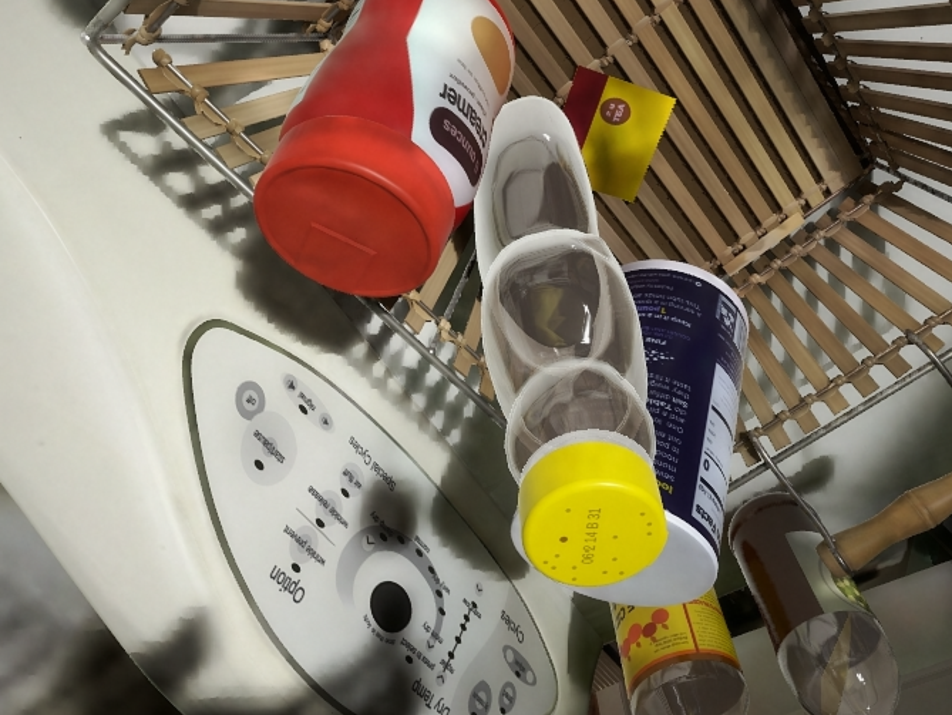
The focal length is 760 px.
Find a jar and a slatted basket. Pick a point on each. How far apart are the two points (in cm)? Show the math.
Jar: at (399, 40), depth: about 26.2 cm
Slatted basket: at (723, 150), depth: about 38.2 cm
Difference across the image: about 14.0 cm
Depth difference = 38.2 - 26.2 = 12.0 cm
Distance = sqrt(difference across the image^2 + depth difference^2) = sqrt(14.0^2 + 12.0^2) = 18.4 cm
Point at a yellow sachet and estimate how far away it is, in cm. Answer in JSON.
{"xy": [632, 121], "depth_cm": 36.8}
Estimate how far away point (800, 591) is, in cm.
46.3
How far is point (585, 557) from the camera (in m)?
0.18
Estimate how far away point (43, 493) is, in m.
0.33
